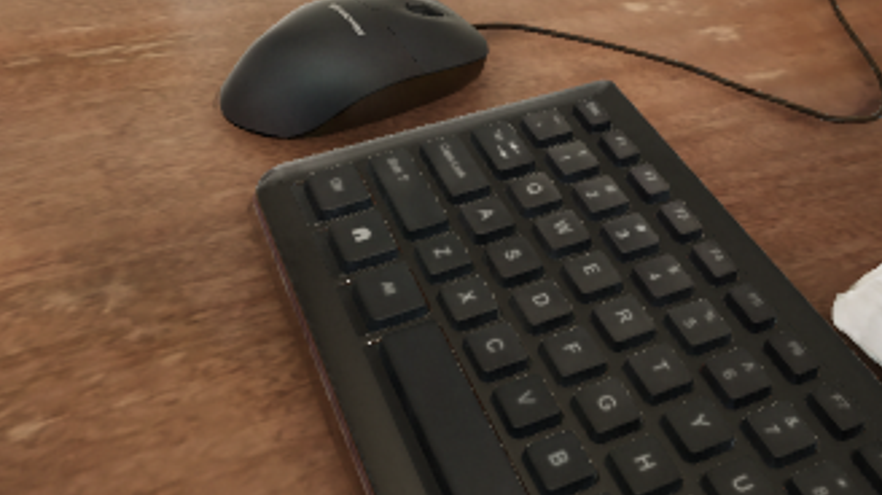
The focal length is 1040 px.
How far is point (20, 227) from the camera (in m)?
0.330
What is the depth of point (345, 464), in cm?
27.4
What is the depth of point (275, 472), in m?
0.270
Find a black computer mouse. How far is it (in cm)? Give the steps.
Pixel: (350, 76)
Endpoints: (220, 97), (470, 26)
Size in pixels = √((470 − 220)² + (97 − 26)²) = 260 px
Real size ≈ 10.2 cm
Depth = focal length × real size / size in pixels = 1040 × 10.2 / 260 = 40.8 cm
